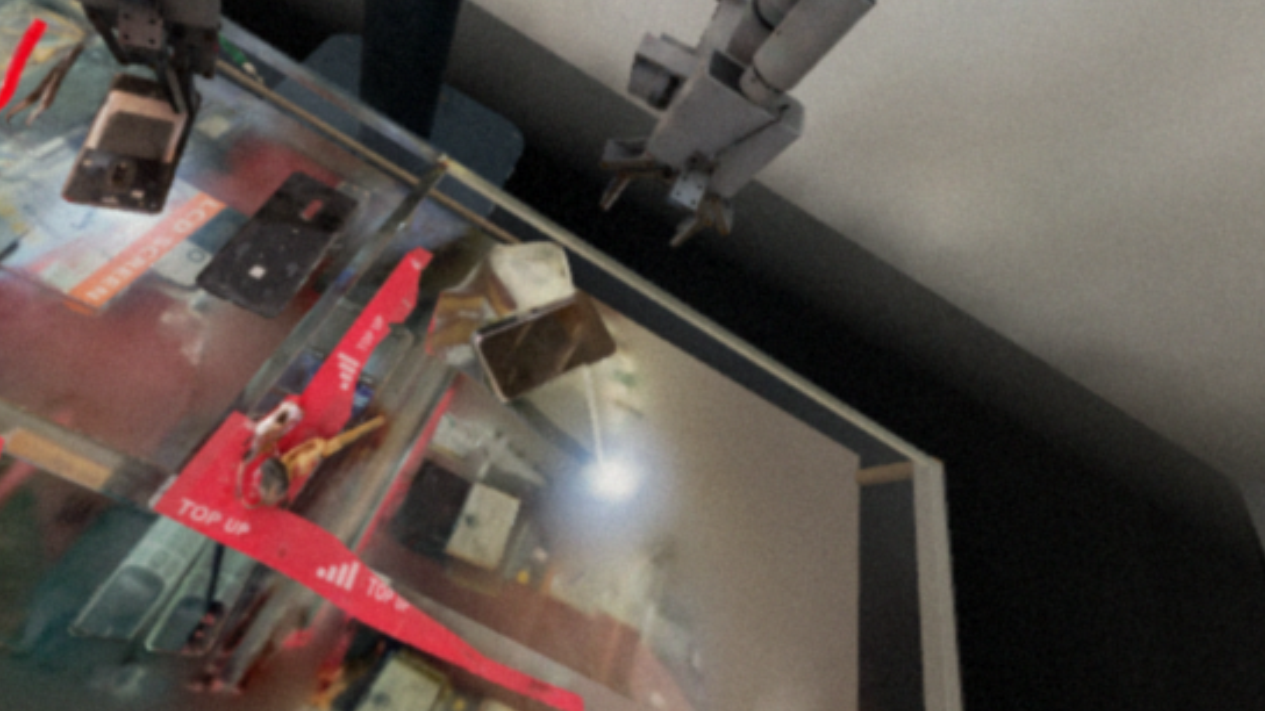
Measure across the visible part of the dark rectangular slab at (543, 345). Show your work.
Actual span ≈ 8.7 cm
Edge pixels: (528, 309), (558, 378)
Span in the image = √((558 − 528)² + (378 − 309)²) = 75 px
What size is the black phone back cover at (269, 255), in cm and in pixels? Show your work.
Actual span ≈ 16.0 cm
Edge pixels: (232, 302), (327, 183)
Span in the image = √((327 − 232)² + (302 − 183)²) = 152 px
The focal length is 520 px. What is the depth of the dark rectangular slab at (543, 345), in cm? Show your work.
Distance from the camera = focal length × actual span / span in the image = 520 × 8.7 / 75 = 60.3 cm
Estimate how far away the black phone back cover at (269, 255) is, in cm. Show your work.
Distance from the camera = focal length × actual span / span in the image = 520 × 16.0 / 152 = 54.7 cm
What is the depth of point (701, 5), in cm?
170.5
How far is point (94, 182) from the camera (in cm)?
47.3
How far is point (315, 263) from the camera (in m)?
0.53
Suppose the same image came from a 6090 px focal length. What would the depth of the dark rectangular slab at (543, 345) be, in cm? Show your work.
Distance from the camera = focal length × actual span / span in the image = 6090 × 8.7 / 75 = 706.4 cm
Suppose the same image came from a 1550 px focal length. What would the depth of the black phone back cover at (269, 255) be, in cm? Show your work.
Distance from the camera = focal length × actual span / span in the image = 1550 × 16.0 / 152 = 163.2 cm
